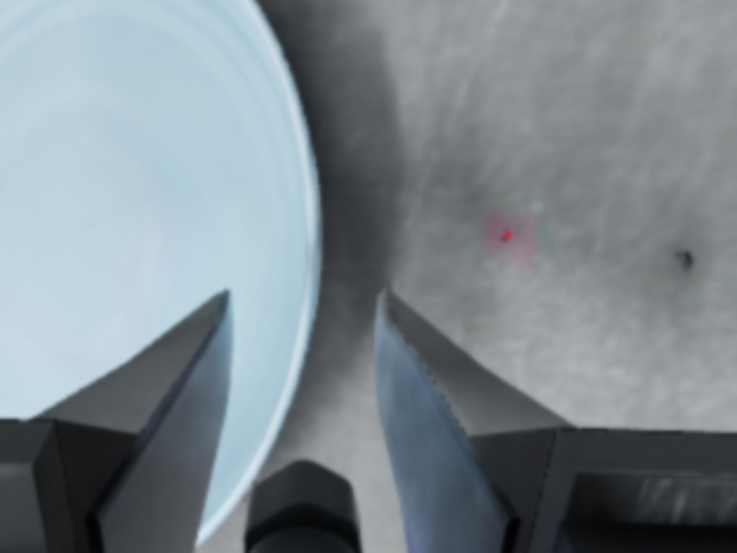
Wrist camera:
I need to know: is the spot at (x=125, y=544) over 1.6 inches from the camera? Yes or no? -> Yes
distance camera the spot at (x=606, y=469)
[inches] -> Looks like 2.3 inches.
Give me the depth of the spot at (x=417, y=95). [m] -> The camera is 0.163 metres from the spot at (x=417, y=95).
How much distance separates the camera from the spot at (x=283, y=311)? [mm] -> Close to 174 millimetres.
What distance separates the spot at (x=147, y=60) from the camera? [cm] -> I'd estimate 19.1 centimetres.
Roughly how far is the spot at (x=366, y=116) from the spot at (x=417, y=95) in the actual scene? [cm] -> Just about 1.4 centimetres.
